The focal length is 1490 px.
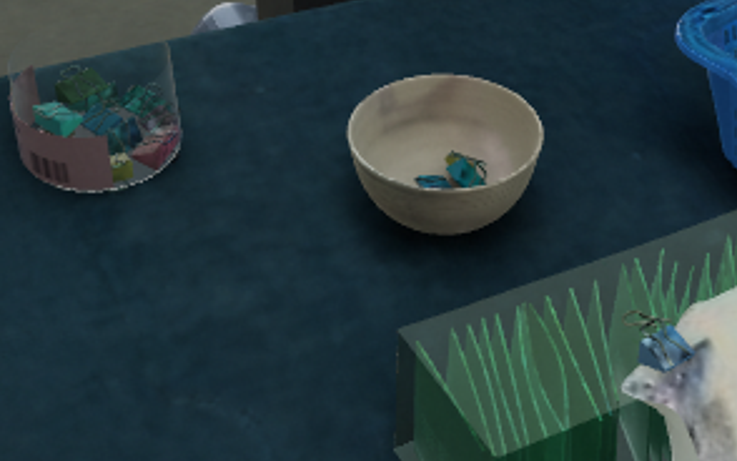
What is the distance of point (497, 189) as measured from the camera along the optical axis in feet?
2.821

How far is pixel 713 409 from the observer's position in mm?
684

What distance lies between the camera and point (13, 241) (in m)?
0.915

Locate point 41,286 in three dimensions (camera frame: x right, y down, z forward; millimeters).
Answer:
(-187, 32, 884)

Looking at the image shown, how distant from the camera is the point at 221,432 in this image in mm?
796

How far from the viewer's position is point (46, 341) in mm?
850

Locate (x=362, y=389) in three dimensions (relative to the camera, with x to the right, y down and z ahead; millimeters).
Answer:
(-3, 86, 817)

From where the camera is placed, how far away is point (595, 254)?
0.897 metres

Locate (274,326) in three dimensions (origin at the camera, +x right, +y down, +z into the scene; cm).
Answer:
(-5.2, 5.4, 85.5)

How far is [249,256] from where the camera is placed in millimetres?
901

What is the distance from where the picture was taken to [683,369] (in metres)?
0.689

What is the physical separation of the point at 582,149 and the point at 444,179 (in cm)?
10.7

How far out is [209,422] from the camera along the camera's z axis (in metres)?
0.802
